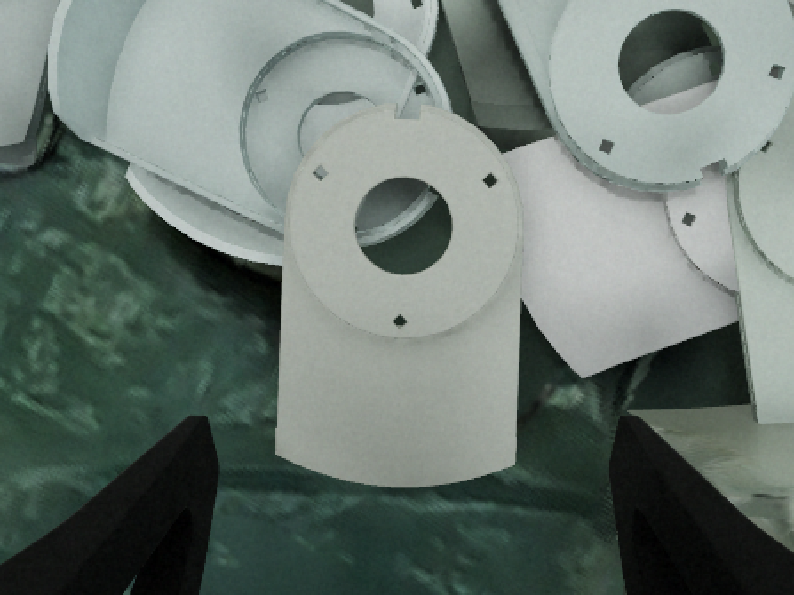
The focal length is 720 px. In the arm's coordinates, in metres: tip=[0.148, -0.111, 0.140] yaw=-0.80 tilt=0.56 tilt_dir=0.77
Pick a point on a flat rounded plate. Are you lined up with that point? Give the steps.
Flat rounded plate: at (331, 423)
Spot straight below the gripper: (418, 387)
Error right in the image ~ -0.020 m
Error up in the image ~ -0.009 m
Image right, in the arm's axes = (cos(yaw), sin(yaw)) = (cos(-0.80), sin(-0.80)) = (0.697, -0.717)
Image up, in the arm's axes = (-sin(yaw), cos(yaw)) = (0.717, 0.697)
Move = error right * image right + error up * image up = -0.020 * (0.697, -0.717) + (-0.009) * (0.717, 0.697) = (-0.020, 0.008) m
Target = tip + move = (0.148, -0.111) + (-0.020, 0.008) = (0.128, -0.103) m
Length of the move = sqrt((-0.020)**2 + 0.008**2) = 0.022 m
Lined up (within 0.02 m)? 0.022 >= 0.02, so no
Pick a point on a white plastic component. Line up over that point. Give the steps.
White plastic component: at (174, 100)
Spot straight below the gripper: (418, 387)
Error right in the image ~ -0.058 m
Error up in the image ~ 0.068 m
Image right, in the arm's axes = (cos(yaw), sin(yaw)) = (cos(-0.80), sin(-0.80)) = (0.697, -0.717)
Image up, in the arm's axes = (-sin(yaw), cos(yaw)) = (0.717, 0.697)
Move = error right * image right + error up * image up = -0.058 * (0.697, -0.717) + 0.068 * (0.717, 0.697) = (0.008, 0.089) m
Target = tip + move = (0.148, -0.111) + (0.008, 0.089) = (0.156, -0.022) m
Length of the move = sqrt(0.008**2 + 0.089**2) = 0.089 m
Lined up already (within 0.02 m)? 0.089 >= 0.02, so no
